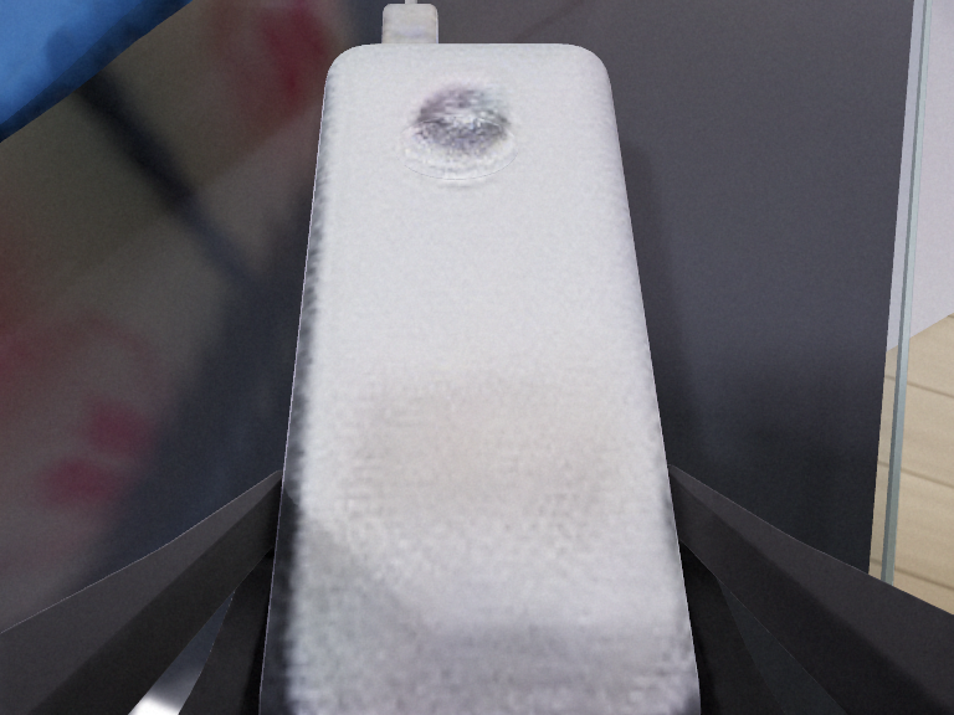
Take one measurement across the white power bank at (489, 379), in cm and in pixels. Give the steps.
Actual size ≈ 6.9 cm
Opposite edges: (293, 379), (654, 379)
Size in the image = 654 - 293 = 361 px
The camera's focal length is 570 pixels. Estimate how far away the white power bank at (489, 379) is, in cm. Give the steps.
Distance from the camera = focal length * actual size / size in the image = 570 * 6.9 / 361 = 10.9 cm
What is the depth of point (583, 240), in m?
0.120
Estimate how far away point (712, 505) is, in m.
0.090
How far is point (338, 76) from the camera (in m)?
0.137
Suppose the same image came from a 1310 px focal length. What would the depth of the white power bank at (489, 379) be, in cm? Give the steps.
Distance from the camera = focal length * actual size / size in the image = 1310 * 6.9 / 361 = 25.0 cm
